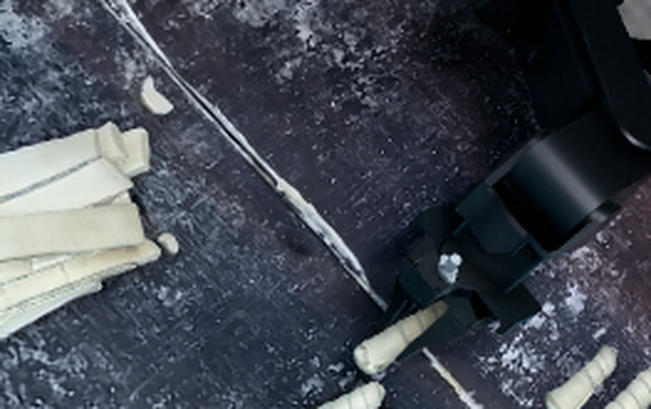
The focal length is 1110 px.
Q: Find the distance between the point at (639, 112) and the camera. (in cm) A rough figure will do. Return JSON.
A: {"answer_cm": 77}
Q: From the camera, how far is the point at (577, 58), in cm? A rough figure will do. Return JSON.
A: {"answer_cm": 79}
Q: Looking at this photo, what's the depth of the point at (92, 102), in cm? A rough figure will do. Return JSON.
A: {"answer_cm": 96}
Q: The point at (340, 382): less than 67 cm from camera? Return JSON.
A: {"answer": false}
